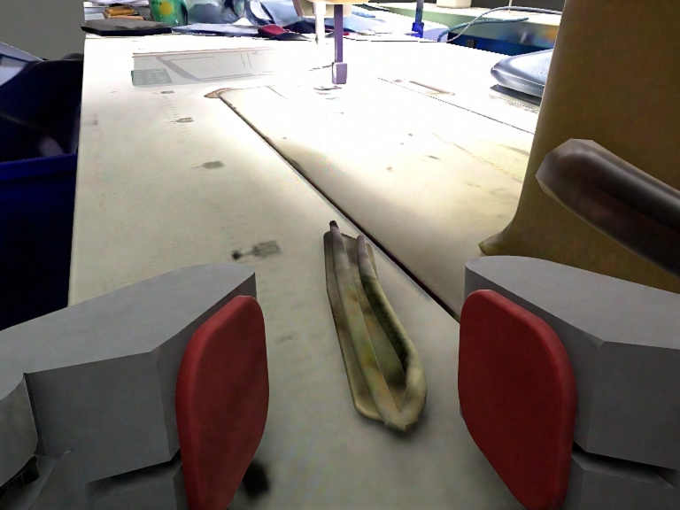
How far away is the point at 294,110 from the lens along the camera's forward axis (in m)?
0.35

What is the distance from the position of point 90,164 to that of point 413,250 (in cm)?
20.3

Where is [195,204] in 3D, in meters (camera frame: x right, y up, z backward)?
(-0.072, 0.025, -0.207)

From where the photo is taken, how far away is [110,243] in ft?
0.58

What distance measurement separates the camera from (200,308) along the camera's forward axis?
0.07 meters

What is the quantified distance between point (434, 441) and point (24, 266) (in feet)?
2.87

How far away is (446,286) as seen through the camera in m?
0.15

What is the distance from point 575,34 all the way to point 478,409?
110mm

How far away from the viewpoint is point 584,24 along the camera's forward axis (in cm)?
11.7

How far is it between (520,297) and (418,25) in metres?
1.06

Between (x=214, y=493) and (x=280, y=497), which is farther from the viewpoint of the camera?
(x=280, y=497)

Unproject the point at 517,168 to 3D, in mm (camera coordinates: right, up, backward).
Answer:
(105, 51, -247)

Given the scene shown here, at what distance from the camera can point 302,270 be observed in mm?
162

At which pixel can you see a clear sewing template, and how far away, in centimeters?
[224, 67], 47.5 centimeters

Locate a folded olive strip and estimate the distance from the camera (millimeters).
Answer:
(368, 328), 131 millimeters

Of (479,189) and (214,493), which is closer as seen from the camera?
(214,493)

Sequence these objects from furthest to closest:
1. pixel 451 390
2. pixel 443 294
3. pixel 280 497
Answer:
pixel 443 294 > pixel 451 390 > pixel 280 497

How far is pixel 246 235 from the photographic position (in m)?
0.18

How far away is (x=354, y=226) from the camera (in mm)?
191
